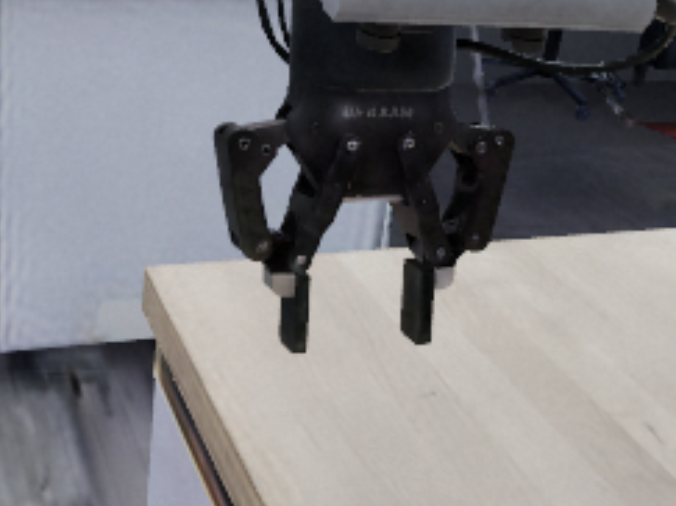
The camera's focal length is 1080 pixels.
- Could you estimate how far the spot at (254, 351) is from the camera? A rough figure will do.
- 27 inches
- Is the spot at (554, 246) out past 76 inches from the camera? True or false?
- false
- Which is nearer in depth, the spot at (226, 343) or the spot at (79, 410)?
- the spot at (226, 343)
- Is the spot at (48, 435) at less than 100 inches from the camera? True or false?
- true
- What distance is the spot at (290, 482) from the camera at? A rough figure will do.
- 23 inches
